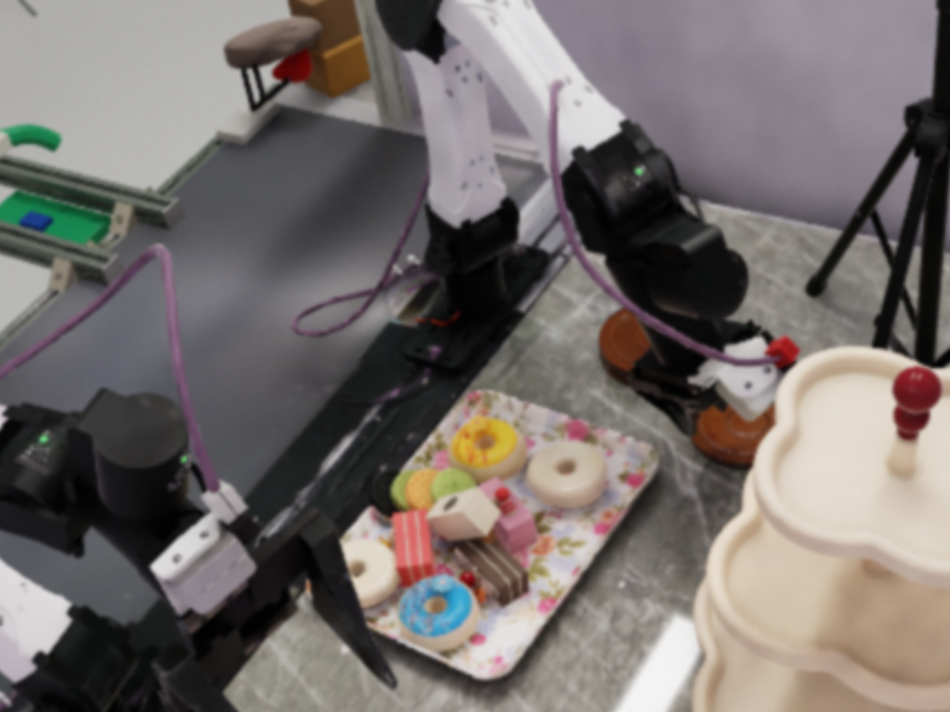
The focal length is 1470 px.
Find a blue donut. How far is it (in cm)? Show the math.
Location: (411, 617)
Edges: (401, 631), (474, 595)
Size in the image = √((474 - 401)² + (631 - 595)²) = 81 px
Real size ≈ 7.0 cm
Distance from the camera = focal length × real size / size in the image = 1470 × 7.0 / 81 = 127.0 cm
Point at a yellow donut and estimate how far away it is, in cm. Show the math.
Location: (473, 455)
Edges: (457, 430), (518, 469)
Size in the image = √((518 - 457)² + (469 - 430)²) = 72 px
Real size ≈ 7.1 cm
Distance from the camera = focal length × real size / size in the image = 1470 × 7.1 / 72 = 145.0 cm
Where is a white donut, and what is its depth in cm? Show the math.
Location: (575, 480)
Edges: (526, 474), (607, 474)
Size in the image = 607 - 526 = 81 px
Real size ≈ 7.3 cm
Distance from the camera = focal length × real size / size in the image = 1470 × 7.3 / 81 = 132.5 cm
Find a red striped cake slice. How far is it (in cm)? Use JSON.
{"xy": [402, 535], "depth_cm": 132.4}
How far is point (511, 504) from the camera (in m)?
1.307
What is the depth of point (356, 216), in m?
1.740
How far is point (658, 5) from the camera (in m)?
1.539
